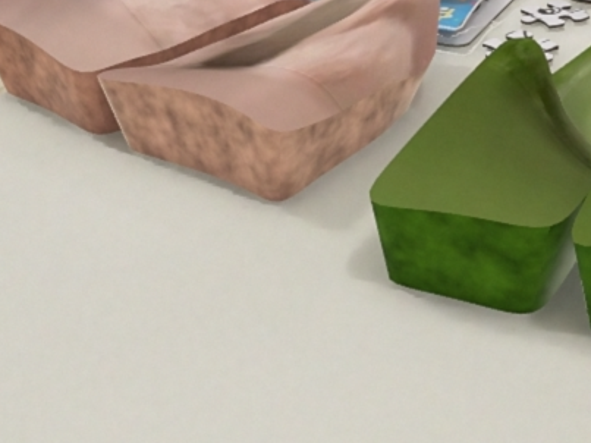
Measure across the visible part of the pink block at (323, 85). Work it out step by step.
Actual span ≈ 13.2 cm
Edges: (145, 155), (436, 41)
Apparent span = √((436 - 145)² + (155 - 41)²) = 313 px
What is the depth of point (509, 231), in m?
0.269
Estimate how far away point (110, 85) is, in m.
0.363
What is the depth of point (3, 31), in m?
0.398
